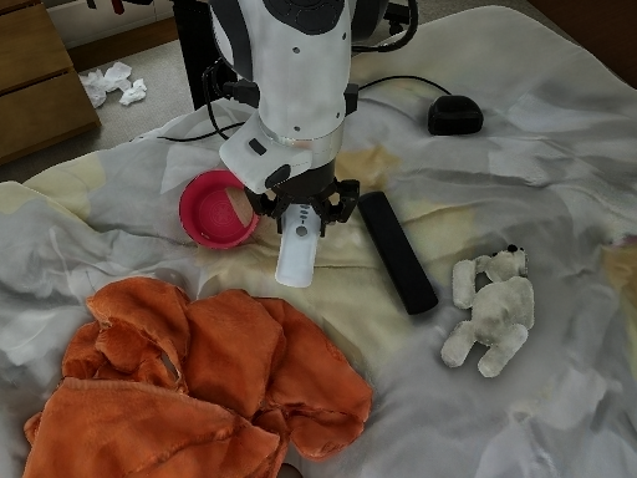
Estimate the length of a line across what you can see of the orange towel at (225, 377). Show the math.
Real size ~ 38.9 cm
Edges: (63, 377), (360, 377)
Apparent size = 360 - 63 = 297 px
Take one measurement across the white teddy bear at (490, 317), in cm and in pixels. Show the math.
Real size ~ 18.5 cm
Edges: (482, 374), (500, 251)
Apparent size = sqrt((500 - 482)**2 + (374 - 251)**2) = 124 px
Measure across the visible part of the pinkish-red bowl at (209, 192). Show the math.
Real size ~ 11.6 cm
Edges: (199, 175), (232, 246)
Apparent size = sqrt((232 - 199)**2 + (246 - 175)**2) = 78 px
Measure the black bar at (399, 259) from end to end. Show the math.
Real size ~ 21.2 cm
Edges: (366, 192), (426, 312)
Apparent size = sqrt((426 - 366)**2 + (312 - 192)**2) = 134 px
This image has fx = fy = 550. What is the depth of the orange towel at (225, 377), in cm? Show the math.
Depth = focal length * real size / apparent size = 550 * 38.9 / 297 = 72.0 cm
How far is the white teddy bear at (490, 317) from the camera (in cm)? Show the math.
Depth = focal length * real size / apparent size = 550 * 18.5 / 124 = 82.1 cm
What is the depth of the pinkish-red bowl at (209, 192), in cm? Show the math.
Depth = focal length * real size / apparent size = 550 * 11.6 / 78 = 81.8 cm
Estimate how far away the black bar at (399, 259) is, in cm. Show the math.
Depth = focal length * real size / apparent size = 550 * 21.2 / 134 = 87.0 cm
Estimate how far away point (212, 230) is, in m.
0.863
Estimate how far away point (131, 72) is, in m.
2.028
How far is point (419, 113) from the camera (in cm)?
101.5
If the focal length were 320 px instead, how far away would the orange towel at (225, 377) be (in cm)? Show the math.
Depth = focal length * real size / apparent size = 320 * 38.9 / 297 = 41.9 cm
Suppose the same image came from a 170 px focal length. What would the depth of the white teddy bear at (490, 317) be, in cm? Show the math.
Depth = focal length * real size / apparent size = 170 * 18.5 / 124 = 25.4 cm
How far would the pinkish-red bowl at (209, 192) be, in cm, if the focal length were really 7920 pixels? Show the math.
Depth = focal length * real size / apparent size = 7920 * 11.6 / 78 = 1177.8 cm
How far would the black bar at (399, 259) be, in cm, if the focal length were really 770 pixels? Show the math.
Depth = focal length * real size / apparent size = 770 * 21.2 / 134 = 121.8 cm
